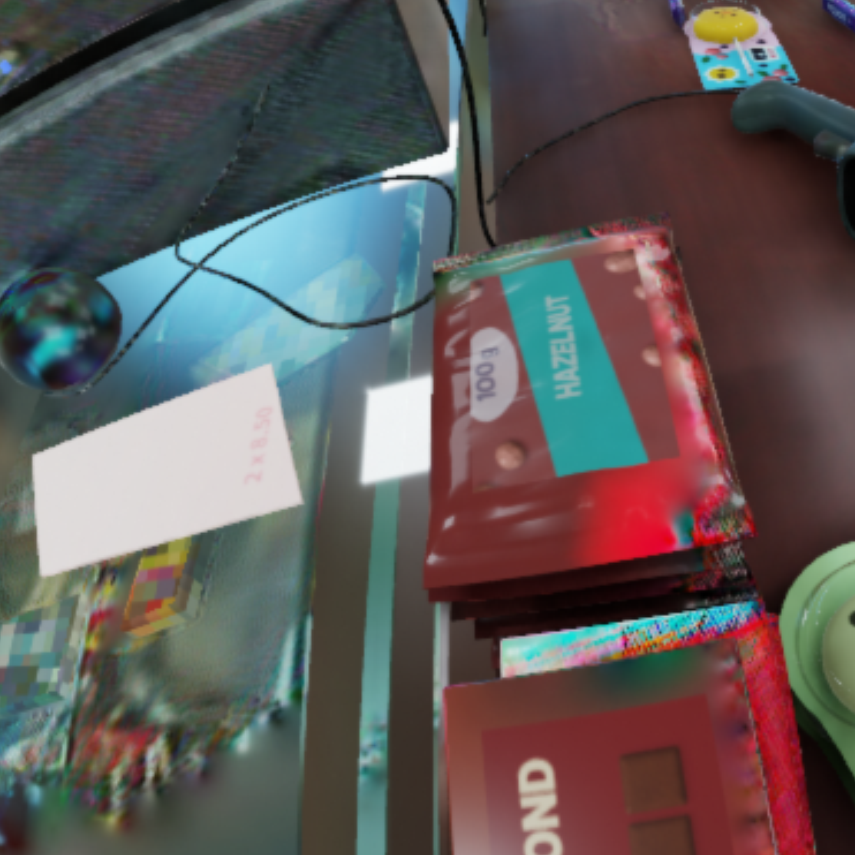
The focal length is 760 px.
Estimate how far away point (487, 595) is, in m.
0.212
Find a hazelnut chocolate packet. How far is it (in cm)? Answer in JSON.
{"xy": [604, 434], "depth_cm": 20.7}
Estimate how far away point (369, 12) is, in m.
0.282
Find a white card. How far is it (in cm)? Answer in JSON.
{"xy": [222, 455], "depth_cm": 27.2}
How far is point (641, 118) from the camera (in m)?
0.514
